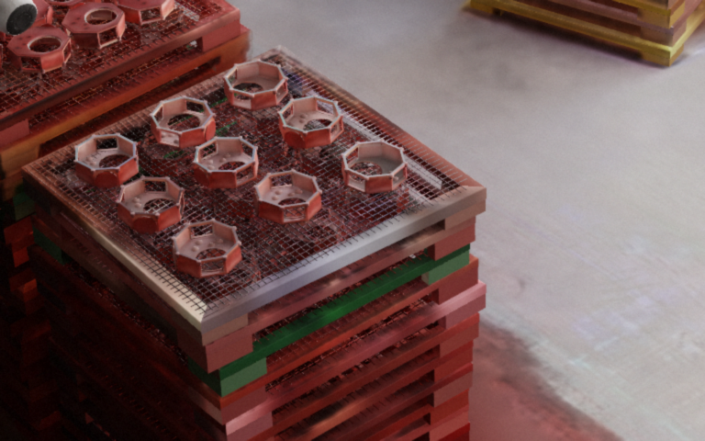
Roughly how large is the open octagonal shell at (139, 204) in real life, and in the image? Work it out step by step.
Real span ≈ 12.8 cm
Opposite edges: (115, 204), (184, 206)
Apparent span = √((184 − 115)² + (206 − 204)²) = 69 px
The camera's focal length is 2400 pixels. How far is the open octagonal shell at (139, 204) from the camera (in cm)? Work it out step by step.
Distance = focal length × real span / apparent span = 2400 × 12.8 / 69 = 445.2 cm
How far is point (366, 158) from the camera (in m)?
4.49
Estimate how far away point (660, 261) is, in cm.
549.0
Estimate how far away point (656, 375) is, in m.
5.17
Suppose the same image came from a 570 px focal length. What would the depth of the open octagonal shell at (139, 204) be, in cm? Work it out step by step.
Distance = focal length × real span / apparent span = 570 × 12.8 / 69 = 105.7 cm
